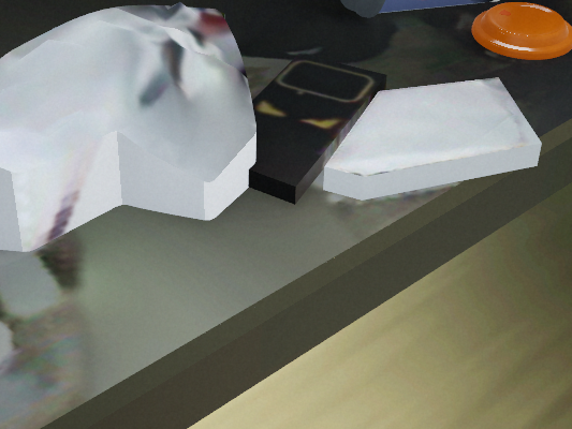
Which is more close to camera, the orange lid near (x=497, y=33) or the white slab near (x=426, y=150)?

The white slab.

How far is the orange lid near (x=497, y=33) to the white slab near (x=426, y=150)?

About 0.21 meters.

Point (x=477, y=171) is how far from the camera?

About 0.77 meters.

distance camera point (x=107, y=118)

About 0.70 meters.

How far into the scene is point (x=187, y=189), counting from the camera?

About 0.71 meters.

How far does point (x=19, y=119) lie from the point of view of this shot?

About 0.68 meters.

